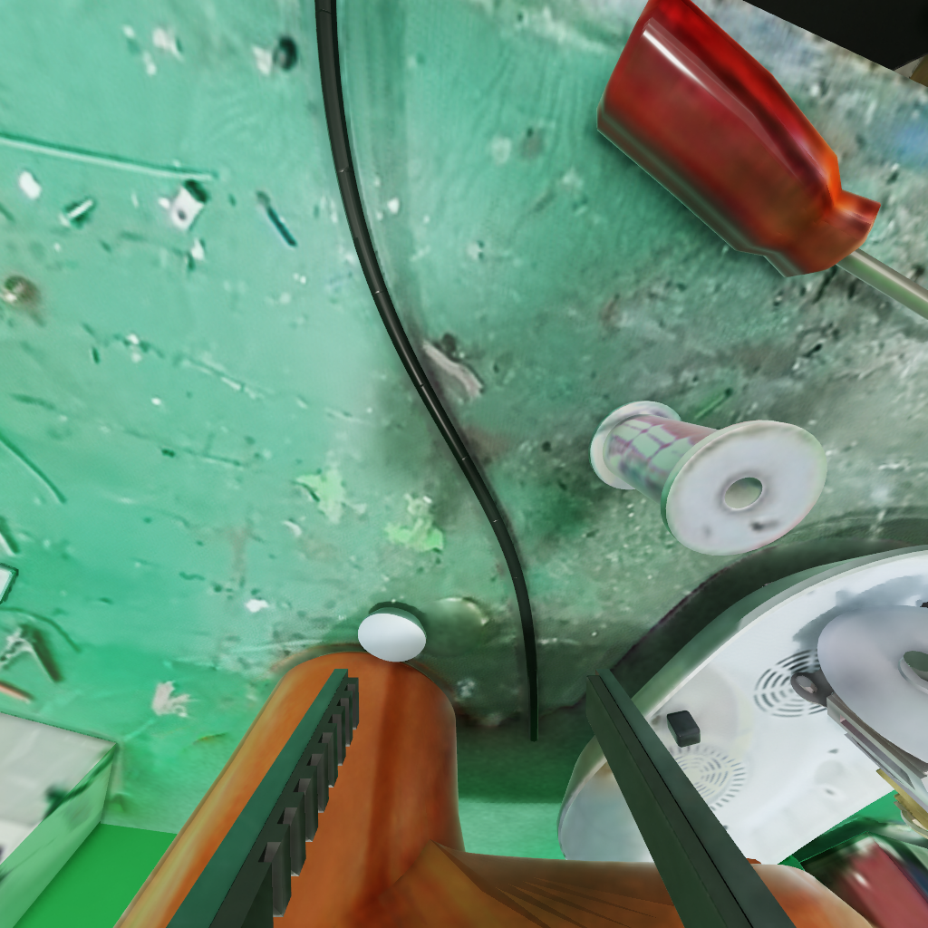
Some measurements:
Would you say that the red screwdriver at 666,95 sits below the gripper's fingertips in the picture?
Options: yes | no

no

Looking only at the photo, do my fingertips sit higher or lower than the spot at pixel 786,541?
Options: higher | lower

lower

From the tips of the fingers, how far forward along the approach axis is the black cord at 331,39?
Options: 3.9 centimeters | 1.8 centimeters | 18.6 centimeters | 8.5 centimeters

1.8 centimeters

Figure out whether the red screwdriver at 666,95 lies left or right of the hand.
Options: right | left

right

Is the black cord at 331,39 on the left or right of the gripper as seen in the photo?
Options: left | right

left

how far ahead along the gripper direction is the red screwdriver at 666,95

0.8 centimeters

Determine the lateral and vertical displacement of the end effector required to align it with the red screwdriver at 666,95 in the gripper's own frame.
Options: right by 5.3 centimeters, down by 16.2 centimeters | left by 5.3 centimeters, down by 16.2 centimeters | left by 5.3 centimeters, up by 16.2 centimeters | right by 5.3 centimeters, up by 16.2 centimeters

right by 5.3 centimeters, up by 16.2 centimeters

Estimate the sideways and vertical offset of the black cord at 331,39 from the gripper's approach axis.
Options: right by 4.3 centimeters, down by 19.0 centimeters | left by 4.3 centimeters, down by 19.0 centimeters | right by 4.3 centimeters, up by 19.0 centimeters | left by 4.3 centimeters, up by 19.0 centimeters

left by 4.3 centimeters, up by 19.0 centimeters

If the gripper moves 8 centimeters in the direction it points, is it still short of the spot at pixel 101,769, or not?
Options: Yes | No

Yes

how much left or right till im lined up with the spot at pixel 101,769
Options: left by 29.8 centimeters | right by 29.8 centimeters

left by 29.8 centimeters

